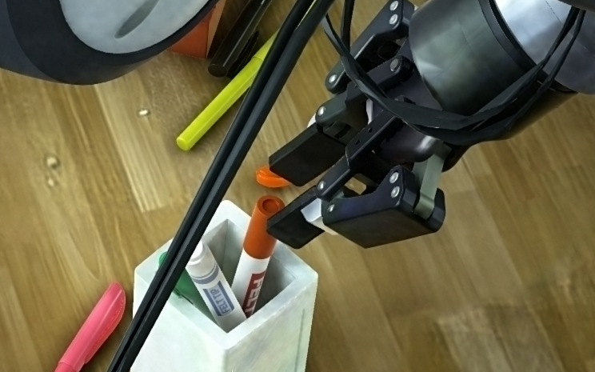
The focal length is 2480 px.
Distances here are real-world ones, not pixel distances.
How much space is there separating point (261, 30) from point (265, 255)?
0.872 ft

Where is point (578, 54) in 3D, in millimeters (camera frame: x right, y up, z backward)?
(122, 57, -1080)

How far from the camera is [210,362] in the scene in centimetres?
124.2

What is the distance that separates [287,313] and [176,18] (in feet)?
2.025

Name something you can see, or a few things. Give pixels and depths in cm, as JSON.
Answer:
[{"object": "black marker", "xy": [231, 51], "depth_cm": 145.0}]

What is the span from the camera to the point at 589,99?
1.467 m

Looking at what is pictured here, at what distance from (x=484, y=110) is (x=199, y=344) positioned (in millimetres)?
261

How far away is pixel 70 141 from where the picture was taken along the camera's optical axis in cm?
141.7

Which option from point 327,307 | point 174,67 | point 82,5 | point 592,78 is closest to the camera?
point 82,5

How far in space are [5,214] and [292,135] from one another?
173 mm

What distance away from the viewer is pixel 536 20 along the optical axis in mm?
1078

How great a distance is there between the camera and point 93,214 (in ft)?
4.550

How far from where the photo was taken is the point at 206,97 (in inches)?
56.87

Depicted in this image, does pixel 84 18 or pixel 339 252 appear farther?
pixel 339 252

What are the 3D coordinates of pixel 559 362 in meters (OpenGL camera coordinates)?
(0.142, -0.096, -1.351)

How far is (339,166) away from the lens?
1173 mm

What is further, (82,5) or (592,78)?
(592,78)

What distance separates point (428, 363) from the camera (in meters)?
1.344
